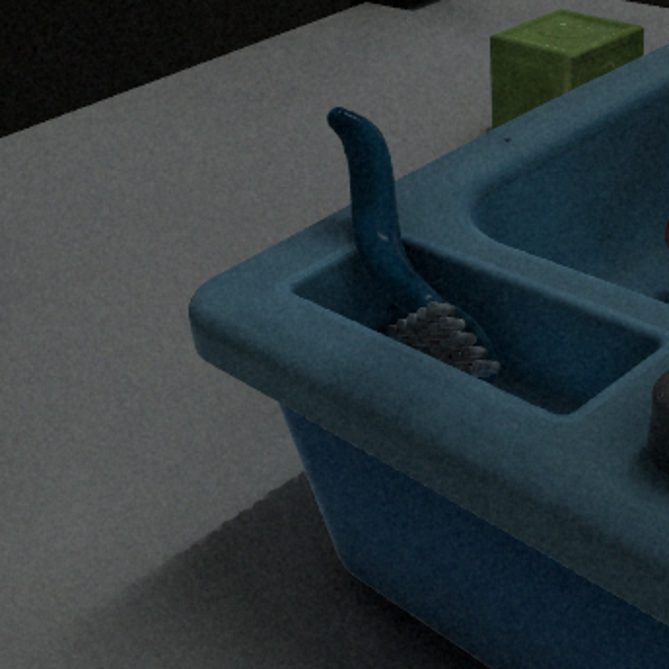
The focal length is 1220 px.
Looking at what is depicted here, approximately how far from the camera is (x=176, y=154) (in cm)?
65.7

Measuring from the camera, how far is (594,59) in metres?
0.589

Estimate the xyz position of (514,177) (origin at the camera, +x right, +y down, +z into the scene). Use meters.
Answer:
(0.055, -0.048, 0.378)

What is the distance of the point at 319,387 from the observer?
0.291 m

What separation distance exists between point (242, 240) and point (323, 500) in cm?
23.7

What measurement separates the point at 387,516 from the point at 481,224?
0.324ft

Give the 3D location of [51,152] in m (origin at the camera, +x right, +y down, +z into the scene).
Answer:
(-0.160, -0.102, 0.675)

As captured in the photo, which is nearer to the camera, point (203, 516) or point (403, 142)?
point (203, 516)

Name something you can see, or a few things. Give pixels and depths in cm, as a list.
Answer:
- blue brush (463,341): 31.4 cm

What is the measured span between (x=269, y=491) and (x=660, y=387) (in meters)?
0.185

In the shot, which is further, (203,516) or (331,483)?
(203,516)

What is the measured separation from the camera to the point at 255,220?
579 millimetres

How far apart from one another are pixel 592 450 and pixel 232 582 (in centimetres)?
15.0

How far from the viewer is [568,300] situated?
0.309 meters

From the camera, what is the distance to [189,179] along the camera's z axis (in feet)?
2.055

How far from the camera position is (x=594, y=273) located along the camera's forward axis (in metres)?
0.425

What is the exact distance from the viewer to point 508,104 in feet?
2.048

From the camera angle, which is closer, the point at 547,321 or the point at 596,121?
the point at 547,321
